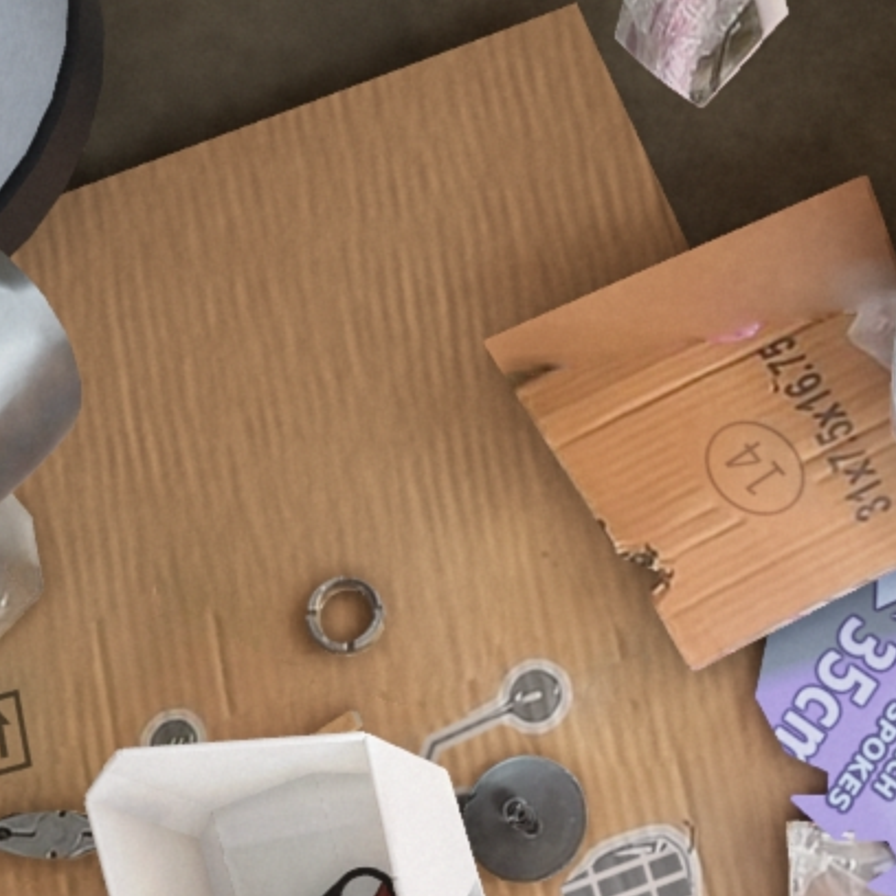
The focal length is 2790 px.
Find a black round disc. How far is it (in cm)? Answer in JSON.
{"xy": [519, 802], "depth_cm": 132.1}
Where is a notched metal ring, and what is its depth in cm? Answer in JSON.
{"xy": [328, 587], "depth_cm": 136.5}
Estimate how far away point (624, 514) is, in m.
1.318
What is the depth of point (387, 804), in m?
1.200
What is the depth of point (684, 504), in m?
1.317
